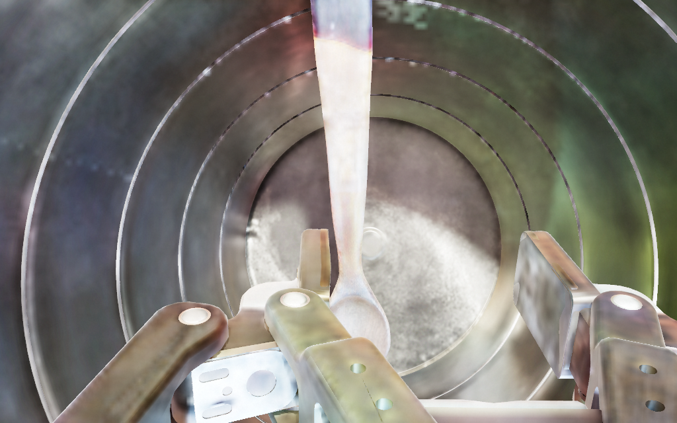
The wooden spoon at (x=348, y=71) is the target. How far do I shift sideways and vertically to align, in centimetres? -> left by 1.6 / up by 3.7
Left or right: which way must the jaws travel to line up with the point at (x=486, y=248)? -> right
Give the horizontal offset in the image from the fingertips to the point at (x=484, y=1). In centimetres, please. -> right by 3.8
Fingertips: closer than 10 cm to the point at (x=591, y=211)? (Y/N) -> N.
